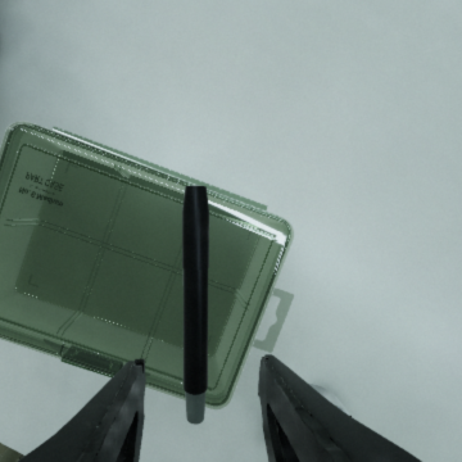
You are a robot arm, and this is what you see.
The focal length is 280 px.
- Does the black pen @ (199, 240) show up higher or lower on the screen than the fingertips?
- higher
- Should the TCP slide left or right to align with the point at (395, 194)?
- right
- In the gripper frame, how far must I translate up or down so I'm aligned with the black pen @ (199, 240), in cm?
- 3 cm up
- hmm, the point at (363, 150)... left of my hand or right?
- right
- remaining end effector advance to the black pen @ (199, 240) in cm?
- 5 cm
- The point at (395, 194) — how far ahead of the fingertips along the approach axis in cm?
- 13 cm
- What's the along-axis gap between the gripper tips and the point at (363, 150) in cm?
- 14 cm
